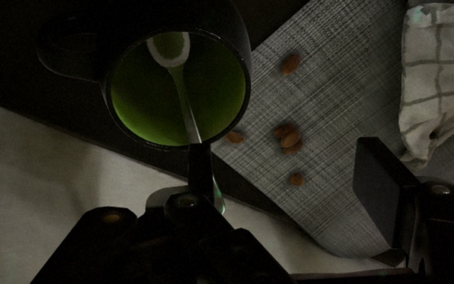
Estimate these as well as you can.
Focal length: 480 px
how far left-right is the spoon located at (174, 51) relative to the hand
No need to be exact. Don't use digits.
=> left four centimetres
Quick one: lateral offset from the jaws to the almond located at (300, 141)? No need to be exact. Don't use digits.
=> right seven centimetres
distance camera the almond located at (300, 141)
No need to be exact. Don't use digits.
=> forty-six centimetres
TCP to point (147, 15), side/vertical/depth components? No need to be exact. Don't use digits.
=> left five centimetres / up three centimetres / forward twelve centimetres
Distance the end effector must still advance to draw even with the spoon located at (174, 51)? No need to be exact. Don't use digits.
=> nineteen centimetres
Give me the range from the camera to point (226, 57). No need to be exact. Don't use digits.
=> thirty-six centimetres
